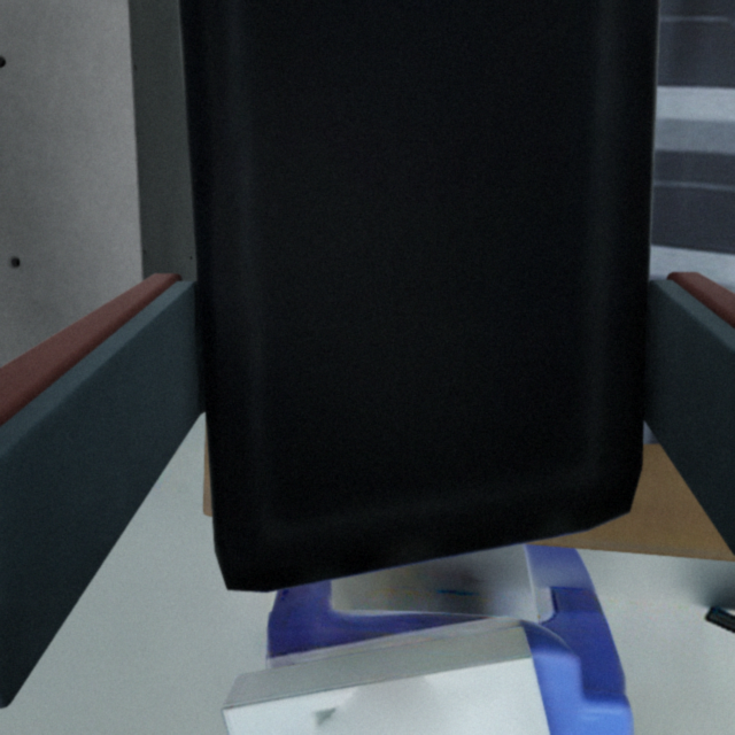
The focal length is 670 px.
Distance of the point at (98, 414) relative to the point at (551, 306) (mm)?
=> 60mm.
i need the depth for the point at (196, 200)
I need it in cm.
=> 9.5cm.
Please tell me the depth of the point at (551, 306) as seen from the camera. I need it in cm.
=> 9.2cm.
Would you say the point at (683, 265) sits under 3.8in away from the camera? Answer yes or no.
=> No.
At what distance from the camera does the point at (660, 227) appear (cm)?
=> 22.1cm.
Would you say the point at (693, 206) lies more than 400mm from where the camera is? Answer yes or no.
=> No.
